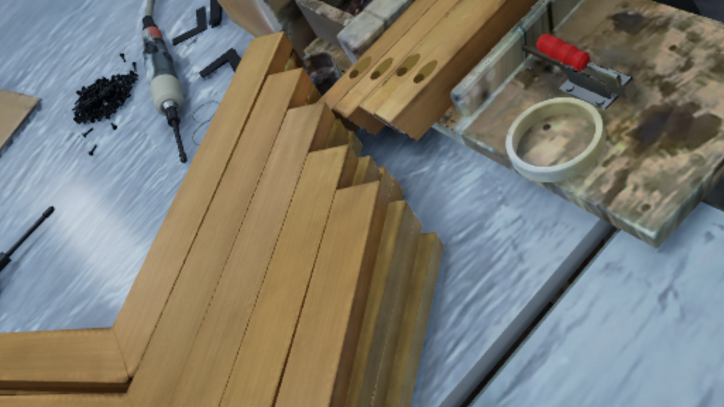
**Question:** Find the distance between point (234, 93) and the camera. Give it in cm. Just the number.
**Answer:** 98.3

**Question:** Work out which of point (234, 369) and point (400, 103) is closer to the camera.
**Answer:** point (234, 369)

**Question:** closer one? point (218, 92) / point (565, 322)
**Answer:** point (565, 322)

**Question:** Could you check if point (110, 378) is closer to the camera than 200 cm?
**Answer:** yes

